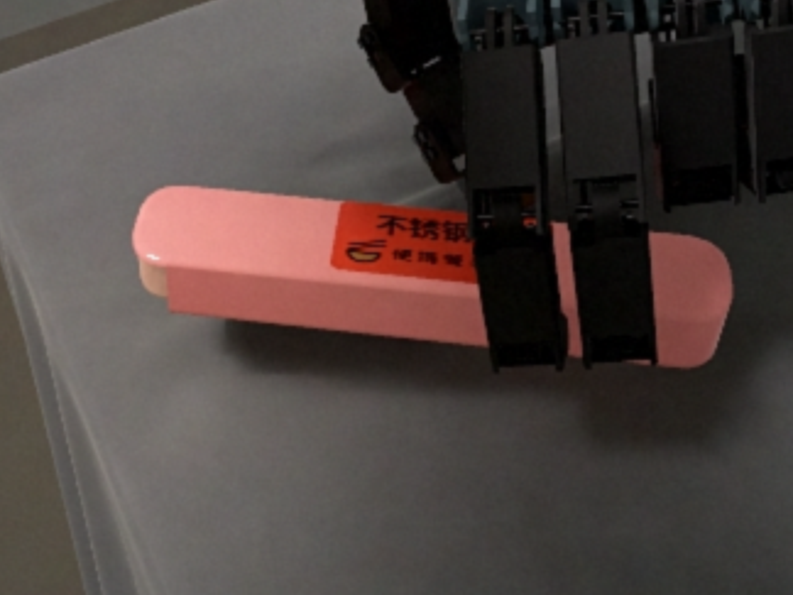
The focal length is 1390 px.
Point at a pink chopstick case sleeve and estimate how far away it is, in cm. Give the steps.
Position in the image: (248, 253)
Opposite edges: (306, 327), (320, 198)
Size in the image = √((320 - 306)² + (327 - 198)²) = 130 px
Actual size ≈ 4.5 cm
Depth = focal length × actual size / size in the image = 1390 × 4.5 / 130 = 48.1 cm
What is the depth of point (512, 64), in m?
0.378
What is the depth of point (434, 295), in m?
0.444
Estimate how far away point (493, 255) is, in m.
0.385
